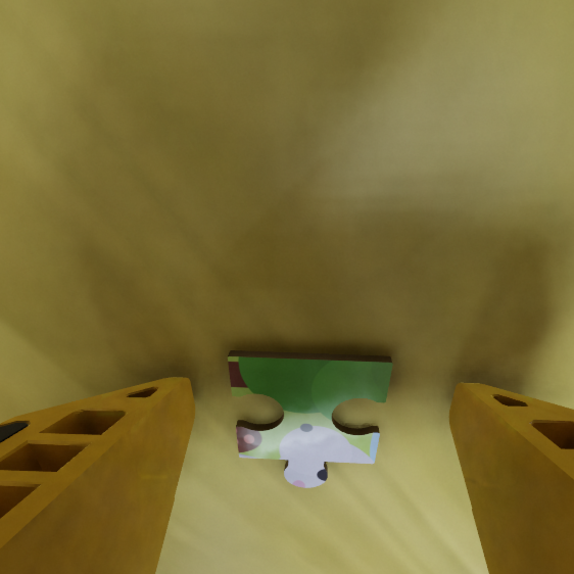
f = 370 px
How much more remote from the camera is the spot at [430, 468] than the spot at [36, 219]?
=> 3 cm
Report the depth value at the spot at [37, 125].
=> 7 cm
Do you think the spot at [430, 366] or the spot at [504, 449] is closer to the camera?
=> the spot at [504, 449]
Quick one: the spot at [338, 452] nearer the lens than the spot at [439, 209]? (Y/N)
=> N
